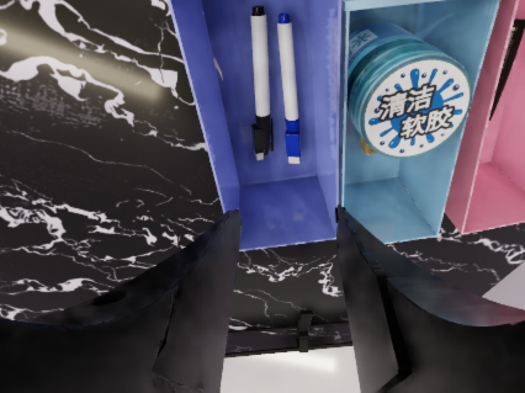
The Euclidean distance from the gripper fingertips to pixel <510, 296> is 0.429 meters.
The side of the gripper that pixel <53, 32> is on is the left.
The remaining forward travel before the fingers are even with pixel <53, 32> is 0.118 meters.
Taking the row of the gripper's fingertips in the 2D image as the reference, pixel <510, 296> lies below it.
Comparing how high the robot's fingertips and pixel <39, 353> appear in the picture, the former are higher.
